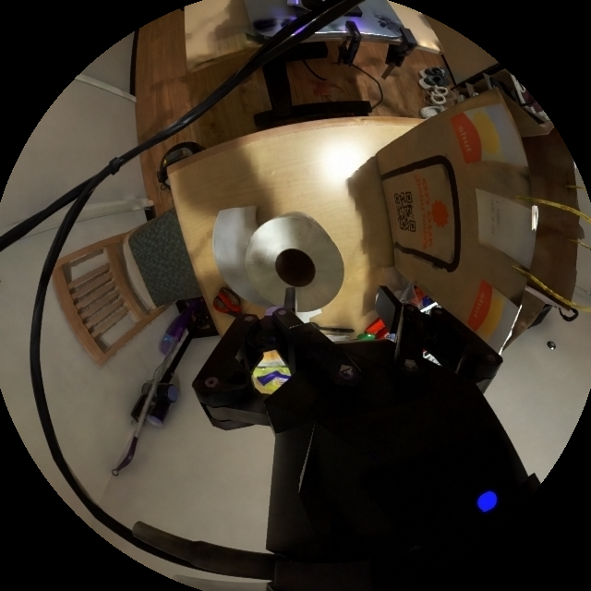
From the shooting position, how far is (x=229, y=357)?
8.4 cm

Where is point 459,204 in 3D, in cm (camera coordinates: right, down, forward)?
(21.4, -11.9, 20.3)

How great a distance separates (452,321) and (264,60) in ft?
0.578

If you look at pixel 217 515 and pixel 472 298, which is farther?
pixel 217 515

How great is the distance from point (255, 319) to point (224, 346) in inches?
1.02

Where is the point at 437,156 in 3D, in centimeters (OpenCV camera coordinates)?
(19.5, -19.1, 20.4)

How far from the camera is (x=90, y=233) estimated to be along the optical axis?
0.664 m

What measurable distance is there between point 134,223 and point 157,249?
0.496 metres

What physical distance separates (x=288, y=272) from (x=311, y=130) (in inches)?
14.39

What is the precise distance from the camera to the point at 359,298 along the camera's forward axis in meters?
0.551

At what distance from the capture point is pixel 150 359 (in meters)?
1.000

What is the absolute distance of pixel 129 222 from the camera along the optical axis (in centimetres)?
95.0

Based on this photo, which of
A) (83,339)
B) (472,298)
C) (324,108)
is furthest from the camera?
(324,108)

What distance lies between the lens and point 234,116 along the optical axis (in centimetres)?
91.8

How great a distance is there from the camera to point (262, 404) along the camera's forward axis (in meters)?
0.072

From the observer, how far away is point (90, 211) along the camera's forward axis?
0.645 metres

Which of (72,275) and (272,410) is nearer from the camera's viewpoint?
(272,410)
